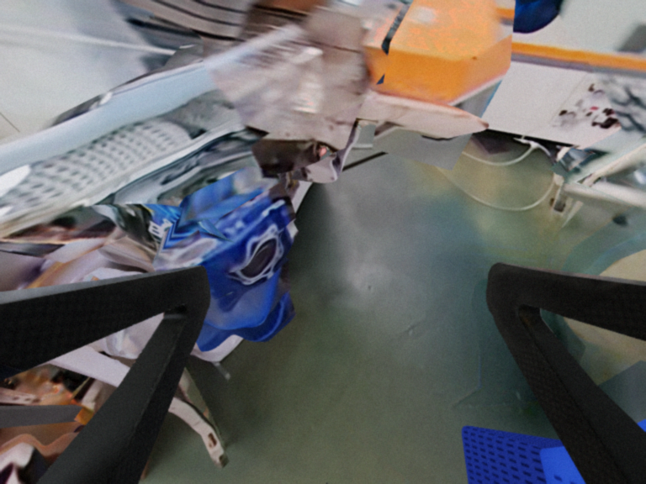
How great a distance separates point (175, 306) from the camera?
0.218 ft

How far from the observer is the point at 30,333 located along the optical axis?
35 millimetres

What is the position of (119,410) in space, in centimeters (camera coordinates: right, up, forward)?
(-4.4, -3.7, 5.6)

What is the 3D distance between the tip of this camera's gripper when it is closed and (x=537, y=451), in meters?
0.94

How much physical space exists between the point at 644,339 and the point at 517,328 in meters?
0.03

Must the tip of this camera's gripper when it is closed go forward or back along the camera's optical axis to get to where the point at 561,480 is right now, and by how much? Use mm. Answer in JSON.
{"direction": "forward", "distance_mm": 485}

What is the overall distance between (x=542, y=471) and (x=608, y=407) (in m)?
0.91

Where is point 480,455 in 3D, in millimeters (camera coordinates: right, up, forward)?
(524, -711, 853)

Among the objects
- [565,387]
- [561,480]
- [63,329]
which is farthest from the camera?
[561,480]

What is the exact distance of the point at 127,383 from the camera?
0.06 metres

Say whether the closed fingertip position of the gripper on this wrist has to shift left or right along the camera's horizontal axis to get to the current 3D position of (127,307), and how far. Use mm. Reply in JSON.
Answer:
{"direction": "left", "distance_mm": 47}

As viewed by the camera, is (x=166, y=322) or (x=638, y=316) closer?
(x=638, y=316)

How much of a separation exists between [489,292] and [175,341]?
96 millimetres

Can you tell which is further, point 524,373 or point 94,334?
point 524,373

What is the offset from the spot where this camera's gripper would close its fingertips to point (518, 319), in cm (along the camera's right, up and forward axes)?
(4.7, -0.9, -1.3)

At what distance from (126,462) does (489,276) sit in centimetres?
10.5

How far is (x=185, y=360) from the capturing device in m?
0.07

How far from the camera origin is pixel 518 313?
73 millimetres

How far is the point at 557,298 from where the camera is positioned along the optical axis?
6.0cm

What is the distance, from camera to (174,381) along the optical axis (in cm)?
6.7

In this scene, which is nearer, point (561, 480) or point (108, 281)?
point (108, 281)

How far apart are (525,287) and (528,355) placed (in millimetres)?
18

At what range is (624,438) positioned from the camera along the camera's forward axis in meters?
0.05

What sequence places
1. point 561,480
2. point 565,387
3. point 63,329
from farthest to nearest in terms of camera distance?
1. point 561,480
2. point 565,387
3. point 63,329

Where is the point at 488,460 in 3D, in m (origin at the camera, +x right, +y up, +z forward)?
(0.525, -0.694, 0.816)

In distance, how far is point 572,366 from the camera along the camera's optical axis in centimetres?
6.3
